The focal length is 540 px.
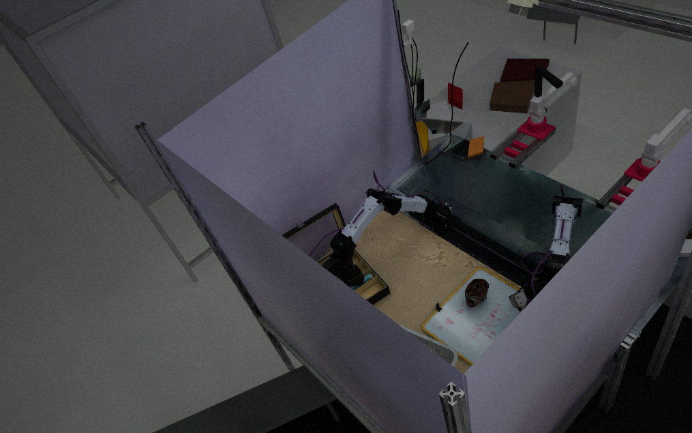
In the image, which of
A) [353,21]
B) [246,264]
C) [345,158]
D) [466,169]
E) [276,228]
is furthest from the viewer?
[466,169]

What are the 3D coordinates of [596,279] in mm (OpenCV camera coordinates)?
(559, 140, 1198)

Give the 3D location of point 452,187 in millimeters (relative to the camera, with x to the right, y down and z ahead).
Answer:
(486, -131, 2458)

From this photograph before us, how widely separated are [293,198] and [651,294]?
1.29 metres

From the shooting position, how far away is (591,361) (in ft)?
5.27

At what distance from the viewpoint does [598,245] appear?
108.6cm

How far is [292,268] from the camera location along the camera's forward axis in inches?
51.78

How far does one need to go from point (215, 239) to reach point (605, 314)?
52.56 inches

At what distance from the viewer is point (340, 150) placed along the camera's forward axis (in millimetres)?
2190

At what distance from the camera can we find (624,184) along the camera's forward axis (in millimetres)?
2242

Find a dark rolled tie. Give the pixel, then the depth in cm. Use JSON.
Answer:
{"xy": [476, 291], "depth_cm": 202.0}

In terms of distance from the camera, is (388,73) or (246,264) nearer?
(246,264)

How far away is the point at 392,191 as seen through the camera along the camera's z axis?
2.52 m

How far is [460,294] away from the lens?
81.48 inches

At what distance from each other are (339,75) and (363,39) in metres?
0.17

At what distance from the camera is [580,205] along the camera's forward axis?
1.74 metres

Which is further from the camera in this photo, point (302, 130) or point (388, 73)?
point (388, 73)

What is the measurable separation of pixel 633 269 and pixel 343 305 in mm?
797
